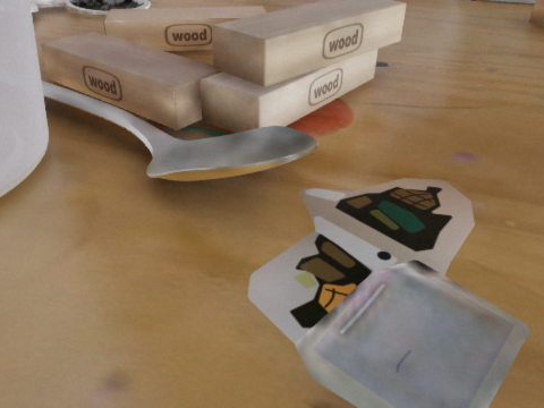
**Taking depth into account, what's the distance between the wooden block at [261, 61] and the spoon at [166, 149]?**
1.5 in

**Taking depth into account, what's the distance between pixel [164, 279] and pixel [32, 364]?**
1.1 in

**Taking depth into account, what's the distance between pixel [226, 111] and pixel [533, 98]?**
4.6 in

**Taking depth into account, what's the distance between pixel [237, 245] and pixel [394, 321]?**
1.5 in

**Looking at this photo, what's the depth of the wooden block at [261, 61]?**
5.8 in

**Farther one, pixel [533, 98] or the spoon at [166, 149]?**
pixel [533, 98]

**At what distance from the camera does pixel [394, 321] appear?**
3.6 in

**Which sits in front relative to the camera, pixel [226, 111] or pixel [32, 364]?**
pixel [32, 364]

